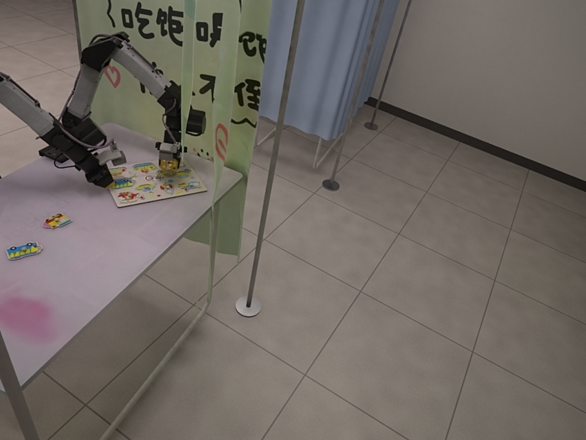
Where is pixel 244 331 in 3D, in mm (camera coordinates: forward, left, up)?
(2031, 219, -498)

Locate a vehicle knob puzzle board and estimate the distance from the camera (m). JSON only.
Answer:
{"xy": [127, 181], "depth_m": 1.511}

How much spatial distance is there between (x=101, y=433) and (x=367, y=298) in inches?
52.18

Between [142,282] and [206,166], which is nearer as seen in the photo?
[206,166]

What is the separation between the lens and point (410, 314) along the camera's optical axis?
7.508ft

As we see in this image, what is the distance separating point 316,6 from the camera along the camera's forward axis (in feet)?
8.337

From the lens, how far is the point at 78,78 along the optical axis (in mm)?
1446

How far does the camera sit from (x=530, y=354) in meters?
2.219

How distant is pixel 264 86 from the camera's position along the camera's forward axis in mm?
2912

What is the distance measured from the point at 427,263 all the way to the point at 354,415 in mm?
1102

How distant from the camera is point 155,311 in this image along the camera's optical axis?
2.031 metres

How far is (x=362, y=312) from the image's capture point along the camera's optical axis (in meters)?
2.241

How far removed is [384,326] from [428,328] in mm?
226

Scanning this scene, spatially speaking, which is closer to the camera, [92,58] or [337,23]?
[92,58]

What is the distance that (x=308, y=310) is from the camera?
7.180 feet

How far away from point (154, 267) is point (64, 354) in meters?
0.573

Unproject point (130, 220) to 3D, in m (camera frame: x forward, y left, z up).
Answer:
(1.372, 0.490, -0.003)

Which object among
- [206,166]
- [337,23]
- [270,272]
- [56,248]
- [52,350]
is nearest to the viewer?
[52,350]
